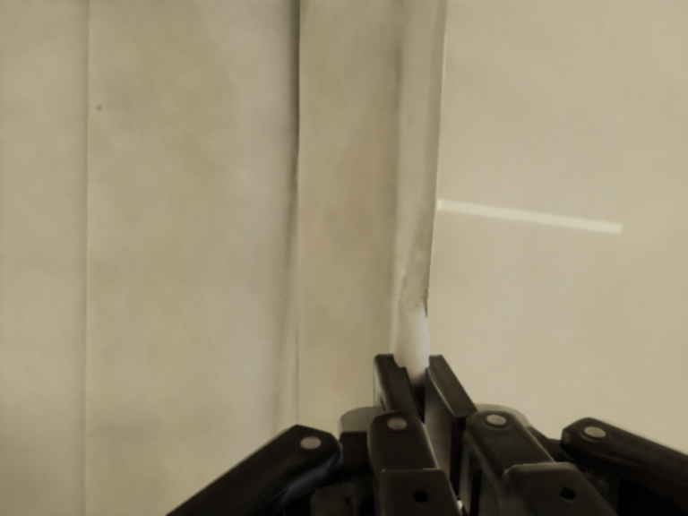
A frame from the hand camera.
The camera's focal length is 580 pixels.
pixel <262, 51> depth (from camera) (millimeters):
225
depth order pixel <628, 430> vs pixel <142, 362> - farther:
pixel <142, 362>
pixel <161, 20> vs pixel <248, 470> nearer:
pixel <248, 470>
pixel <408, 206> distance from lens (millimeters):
180
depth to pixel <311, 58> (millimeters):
215
